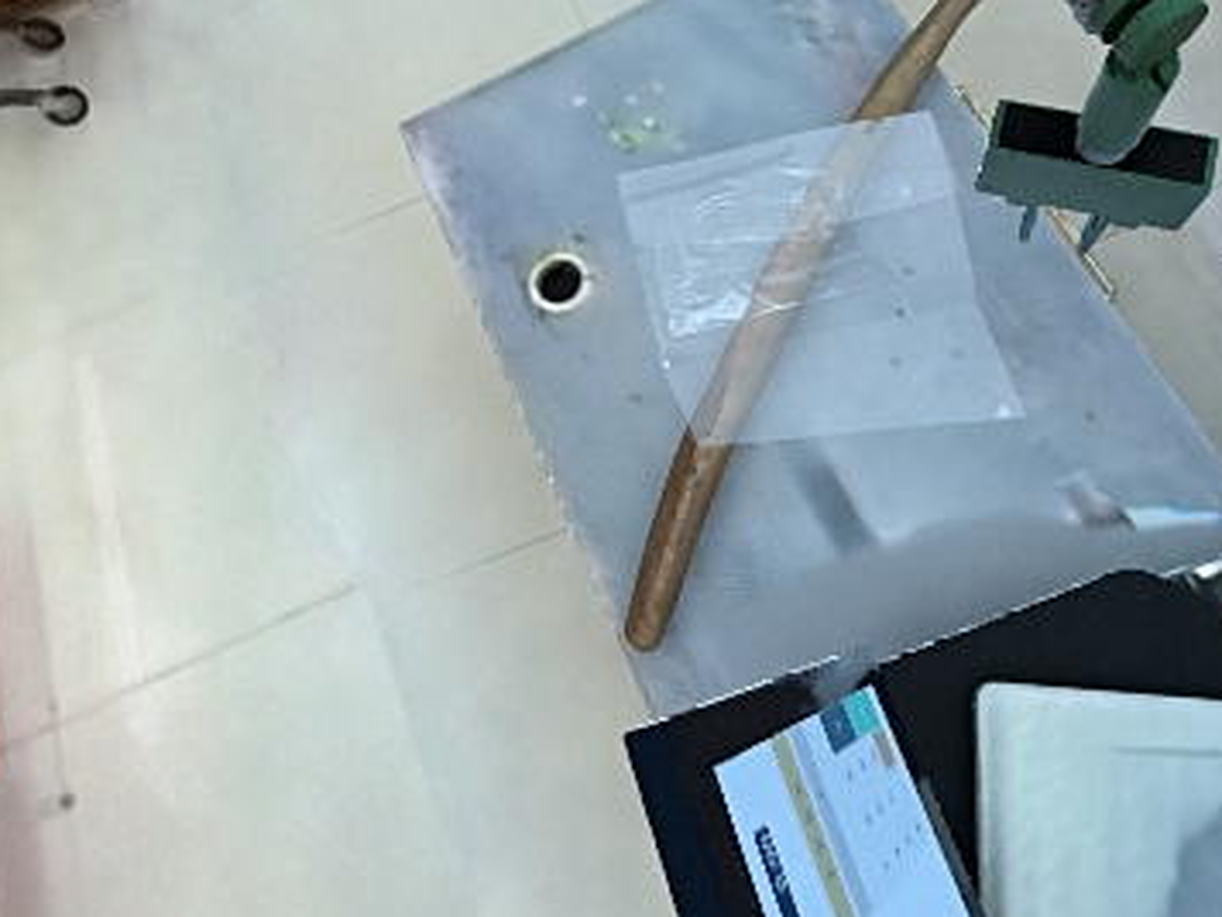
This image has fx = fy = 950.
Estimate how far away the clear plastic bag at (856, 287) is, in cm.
98.8
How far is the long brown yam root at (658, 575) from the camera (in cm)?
88.8
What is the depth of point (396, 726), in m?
1.697
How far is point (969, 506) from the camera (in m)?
0.925
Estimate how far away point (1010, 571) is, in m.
0.900
